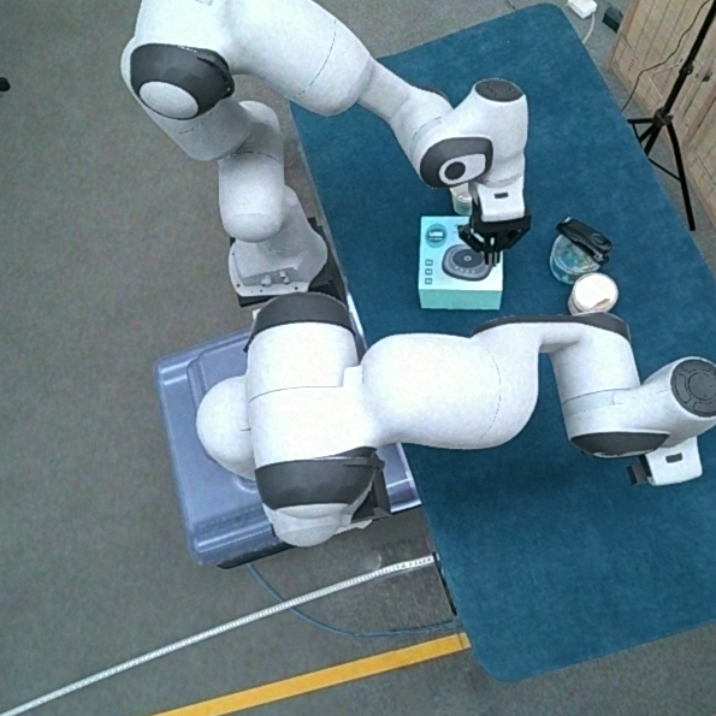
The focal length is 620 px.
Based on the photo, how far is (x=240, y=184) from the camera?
3.279 feet

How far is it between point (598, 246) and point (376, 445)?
81.3 centimetres

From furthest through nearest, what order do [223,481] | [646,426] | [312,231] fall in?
[223,481]
[312,231]
[646,426]

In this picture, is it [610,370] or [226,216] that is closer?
[610,370]

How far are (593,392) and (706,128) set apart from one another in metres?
1.572

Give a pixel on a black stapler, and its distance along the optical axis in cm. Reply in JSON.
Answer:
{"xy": [574, 235], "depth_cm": 121.6}

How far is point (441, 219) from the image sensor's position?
126.7 centimetres

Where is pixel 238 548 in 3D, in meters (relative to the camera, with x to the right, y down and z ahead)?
(-0.304, 0.485, 1.581)

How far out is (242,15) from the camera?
684mm

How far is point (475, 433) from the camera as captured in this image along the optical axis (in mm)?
574

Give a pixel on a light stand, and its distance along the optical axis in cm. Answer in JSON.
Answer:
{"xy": [656, 128], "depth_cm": 183.5}

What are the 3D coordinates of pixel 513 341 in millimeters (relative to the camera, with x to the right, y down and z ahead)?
(159, -17, 632)

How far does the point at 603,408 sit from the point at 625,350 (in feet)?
0.269

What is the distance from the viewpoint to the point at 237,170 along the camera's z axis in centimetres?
100.8

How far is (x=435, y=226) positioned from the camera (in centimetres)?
126.3

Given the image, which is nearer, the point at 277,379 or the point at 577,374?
the point at 277,379

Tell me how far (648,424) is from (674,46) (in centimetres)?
166.7

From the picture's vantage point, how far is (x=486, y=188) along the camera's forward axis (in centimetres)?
96.4

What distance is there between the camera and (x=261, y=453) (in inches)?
21.95
